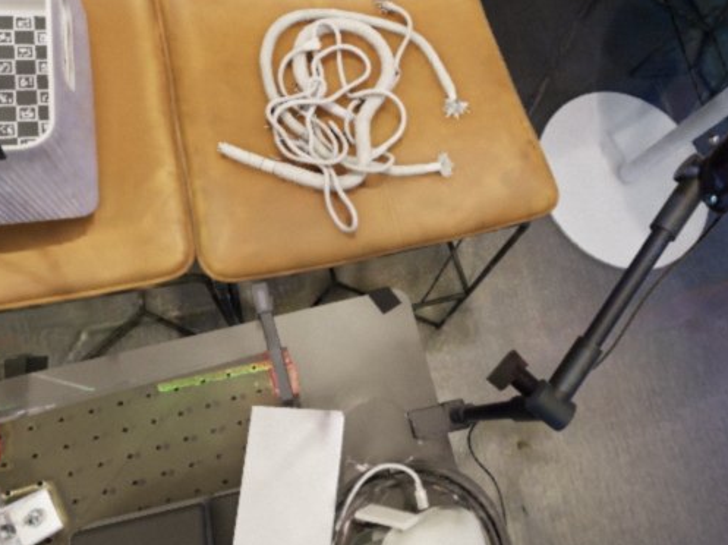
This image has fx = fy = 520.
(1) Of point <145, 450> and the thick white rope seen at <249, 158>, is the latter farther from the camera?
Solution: yes
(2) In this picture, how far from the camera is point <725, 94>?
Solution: 1111 millimetres from the camera.
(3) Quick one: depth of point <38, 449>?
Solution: About 525 millimetres.
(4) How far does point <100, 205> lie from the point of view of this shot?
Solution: I'd say 611 millimetres.
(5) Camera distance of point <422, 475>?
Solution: 546 millimetres or so.
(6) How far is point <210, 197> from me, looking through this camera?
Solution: Roughly 605 millimetres from the viewpoint.
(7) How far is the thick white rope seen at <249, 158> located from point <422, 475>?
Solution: The distance is about 401 millimetres.
